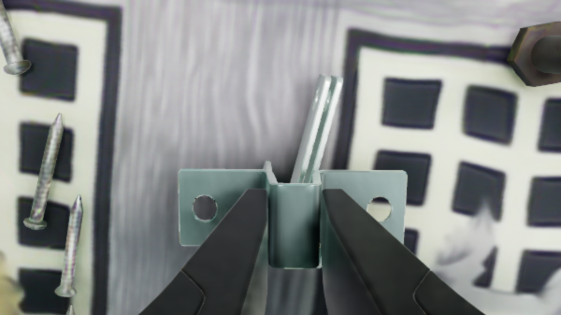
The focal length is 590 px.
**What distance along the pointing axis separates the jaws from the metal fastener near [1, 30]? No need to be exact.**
3 centimetres.

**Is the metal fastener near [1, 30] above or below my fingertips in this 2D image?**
Above.

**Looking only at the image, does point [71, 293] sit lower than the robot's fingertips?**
Yes.

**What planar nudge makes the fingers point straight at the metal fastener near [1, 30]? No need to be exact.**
7 centimetres left, 3 centimetres up.

